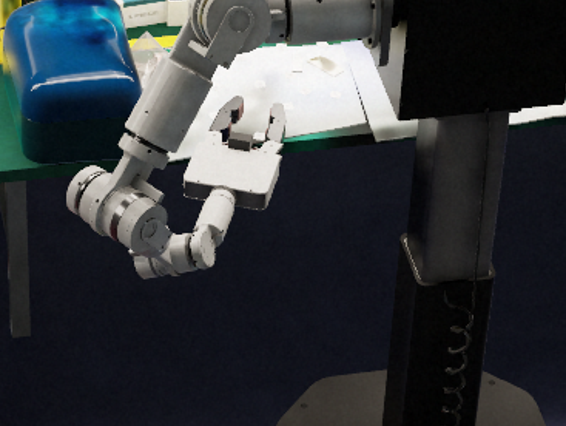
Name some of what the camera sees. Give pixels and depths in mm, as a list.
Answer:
- dark blue rounded box (77,87): 4339 mm

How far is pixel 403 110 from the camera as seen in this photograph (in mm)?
3869

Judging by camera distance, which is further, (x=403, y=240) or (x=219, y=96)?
(x=219, y=96)

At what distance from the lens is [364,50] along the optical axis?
15.552ft

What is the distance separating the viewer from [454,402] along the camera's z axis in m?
4.36

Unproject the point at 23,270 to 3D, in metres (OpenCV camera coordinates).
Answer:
(-0.543, 0.121, 5.024)

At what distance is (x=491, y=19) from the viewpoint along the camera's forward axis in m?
3.79

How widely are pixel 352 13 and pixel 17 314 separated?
5.212 feet

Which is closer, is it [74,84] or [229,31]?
[229,31]

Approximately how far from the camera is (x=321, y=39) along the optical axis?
3.79 metres

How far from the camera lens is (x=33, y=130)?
437.4 cm

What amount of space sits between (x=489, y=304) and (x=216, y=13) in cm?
85.2

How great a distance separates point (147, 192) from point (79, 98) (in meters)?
0.56

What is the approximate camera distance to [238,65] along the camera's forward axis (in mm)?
4684

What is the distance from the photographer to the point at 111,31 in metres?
4.45

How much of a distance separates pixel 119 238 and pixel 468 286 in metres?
0.69

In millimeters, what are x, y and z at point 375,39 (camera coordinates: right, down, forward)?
(146, -273, 3779)

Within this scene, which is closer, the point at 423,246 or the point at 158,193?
the point at 158,193
